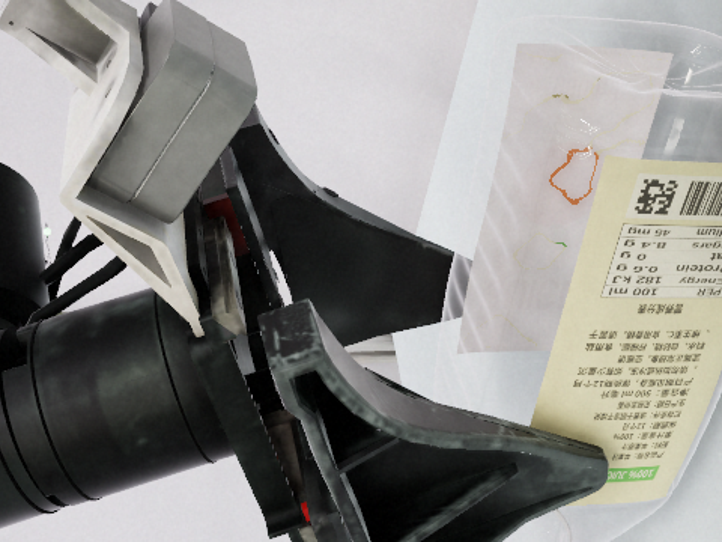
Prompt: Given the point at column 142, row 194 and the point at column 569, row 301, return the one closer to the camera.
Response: the point at column 142, row 194

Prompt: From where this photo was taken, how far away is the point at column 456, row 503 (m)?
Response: about 0.250m

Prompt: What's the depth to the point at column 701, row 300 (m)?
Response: about 0.249m

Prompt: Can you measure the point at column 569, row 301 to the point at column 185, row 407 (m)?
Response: about 0.110m

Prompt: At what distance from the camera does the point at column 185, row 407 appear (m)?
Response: about 0.255m

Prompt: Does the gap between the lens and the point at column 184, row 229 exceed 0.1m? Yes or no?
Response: yes

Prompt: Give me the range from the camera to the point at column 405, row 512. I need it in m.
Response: about 0.251m

